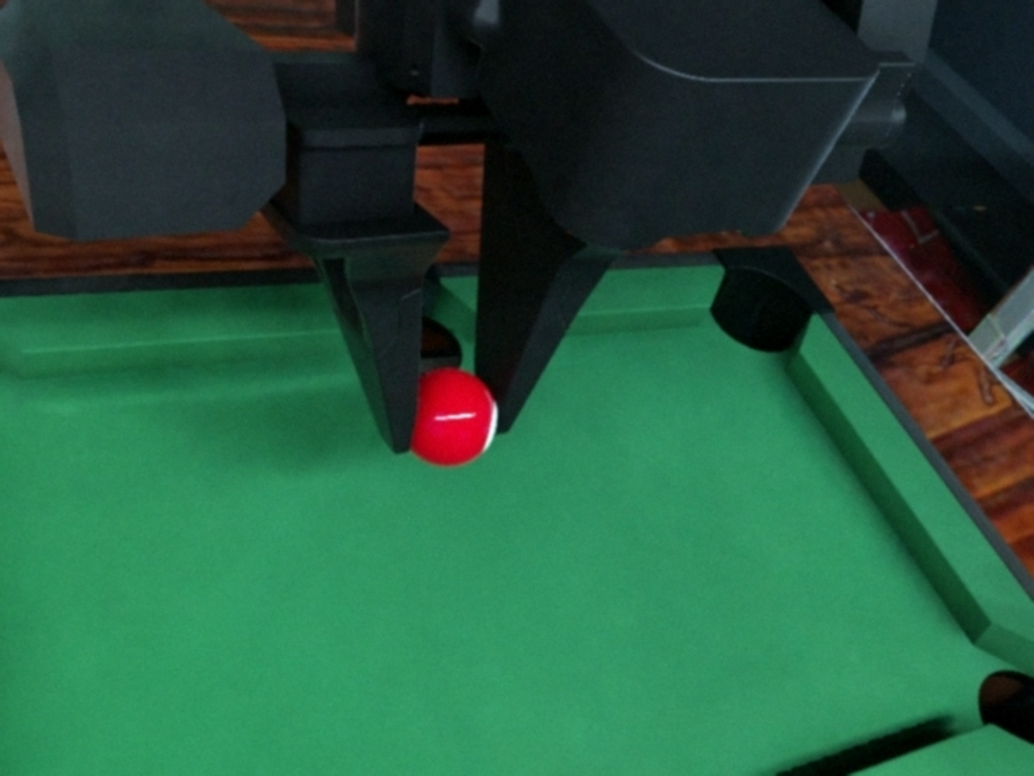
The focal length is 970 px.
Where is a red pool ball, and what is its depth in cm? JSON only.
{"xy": [458, 400], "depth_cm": 23.8}
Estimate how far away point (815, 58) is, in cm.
14.4
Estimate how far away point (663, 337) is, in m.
0.375
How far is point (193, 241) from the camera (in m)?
0.416
